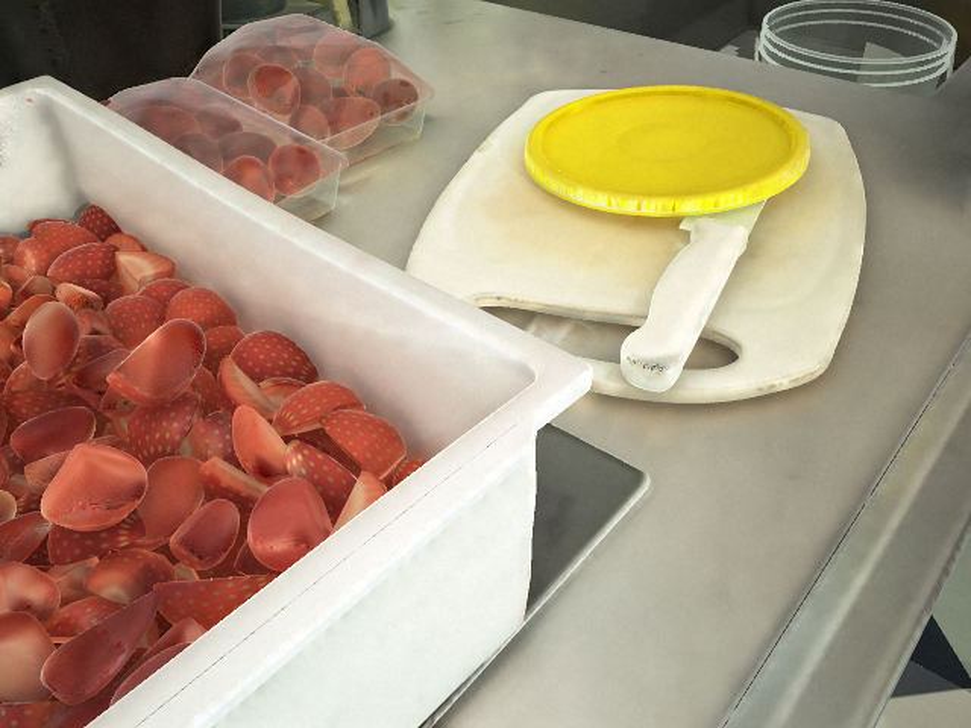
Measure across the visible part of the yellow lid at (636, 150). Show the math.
Actual span ≈ 16.0 cm
Opposite edges: (524, 150), (809, 150)
Span in the image = 809 - 524 = 285 px
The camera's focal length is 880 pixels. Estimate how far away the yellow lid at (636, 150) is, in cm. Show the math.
Distance = focal length * actual span / span in the image = 880 * 16.0 / 285 = 49.4 cm
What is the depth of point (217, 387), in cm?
30.5
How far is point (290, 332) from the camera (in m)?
0.317
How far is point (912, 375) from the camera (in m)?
0.384
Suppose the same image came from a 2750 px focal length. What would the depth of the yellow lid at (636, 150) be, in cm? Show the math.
Distance = focal length * actual span / span in the image = 2750 * 16.0 / 285 = 154.4 cm
